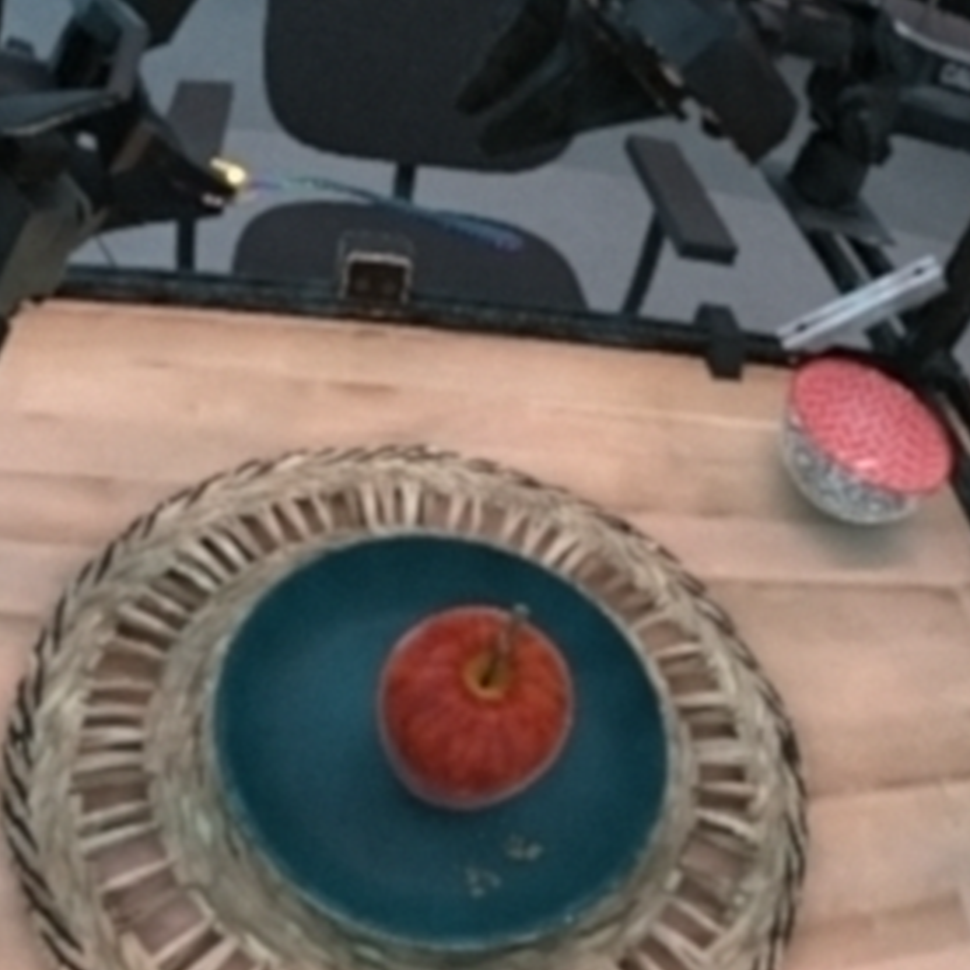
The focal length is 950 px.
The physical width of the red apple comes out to 7.2 centimetres.
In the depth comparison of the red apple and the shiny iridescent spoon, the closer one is the red apple.
